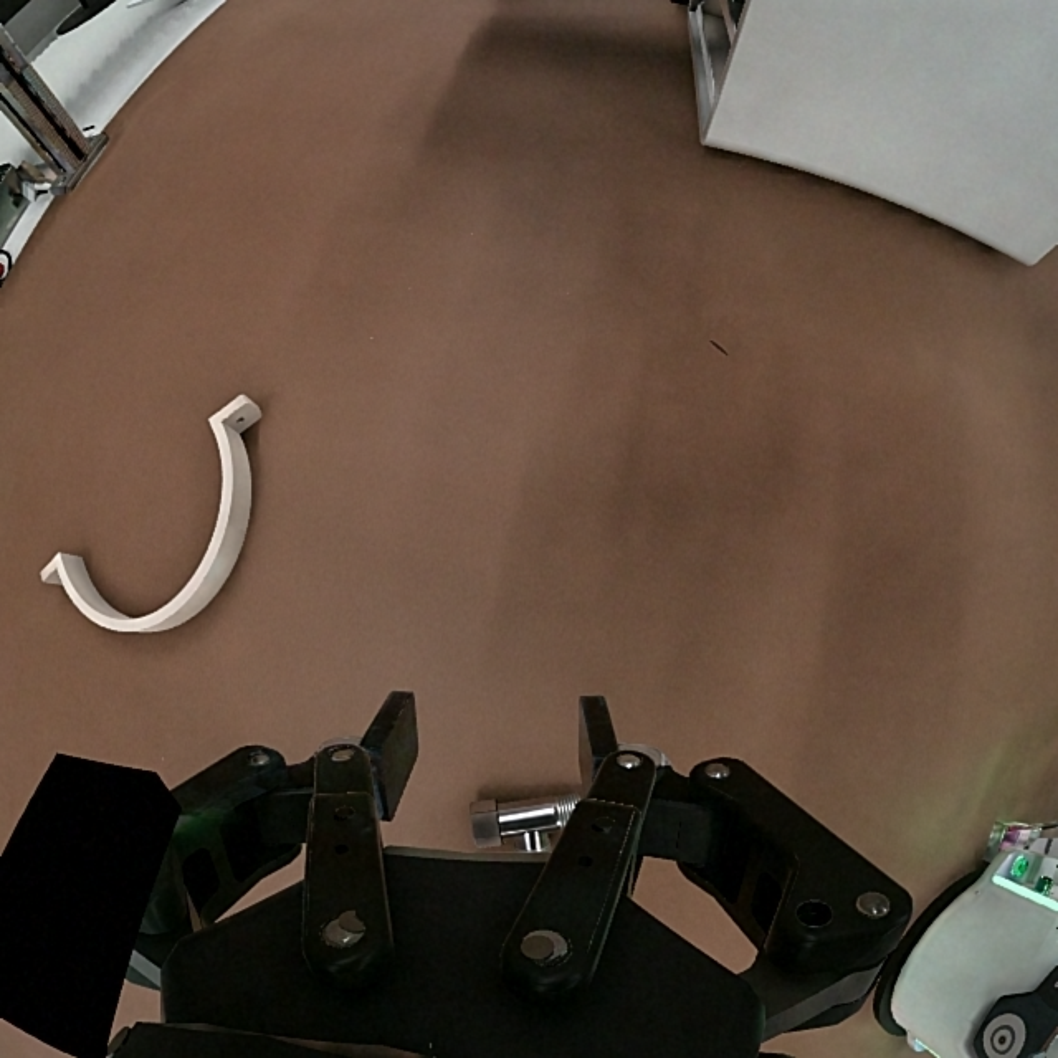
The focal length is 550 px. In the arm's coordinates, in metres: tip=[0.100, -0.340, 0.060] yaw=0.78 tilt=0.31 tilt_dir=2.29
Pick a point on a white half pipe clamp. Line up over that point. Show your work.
White half pipe clamp: at (63, 574)
Where the gripper would land: (512, 678)
Gap right in the picture ≈ -0.297 m
Gap up in the picture ≈ 0.048 m
Picture right, in the arm's axes = (cos(yaw), sin(yaw)) = (cos(0.78), sin(0.78)) = (0.711, 0.703)
Picture up, in the arm's axes = (-sin(yaw), cos(yaw)) = (-0.703, 0.711)
Move = gap right × picture right + gap up × picture up = -0.297 × (0.711, 0.703) + 0.048 × (-0.703, 0.711) = (-0.245, -0.175) m
Goal = tip + move = (0.100, -0.340) + (-0.245, -0.175) = (-0.145, -0.515) m
Length of the move = √((-0.245)² + (-0.175)²) = 0.301 m
Lined up before the move (within 0.02 m)? 0.301 ≥ 0.02, so no
